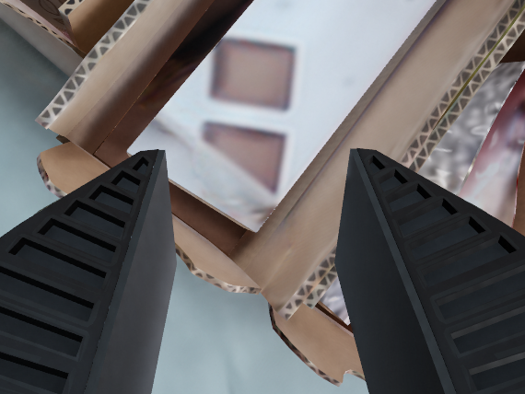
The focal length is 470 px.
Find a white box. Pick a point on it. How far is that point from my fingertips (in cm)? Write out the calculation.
Where the fingertips would meet: pixel (256, 211), depth ≈ 8.9 cm
White box: pixel (297, 105), depth ≈ 23.0 cm
Forward = object depth − fingertip depth = 23.0 − 8.9 = 14.1 cm
Right of the fingertips ≈ 2.4 cm
Down from the fingertips ≈ -3.9 cm
Total distance = √(forward² + right² + down²) = √(14.1² + 2.4² + (-3.9)²) = 14.8 cm
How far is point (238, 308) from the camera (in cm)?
37.5
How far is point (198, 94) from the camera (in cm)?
22.1
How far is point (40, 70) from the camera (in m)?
0.345
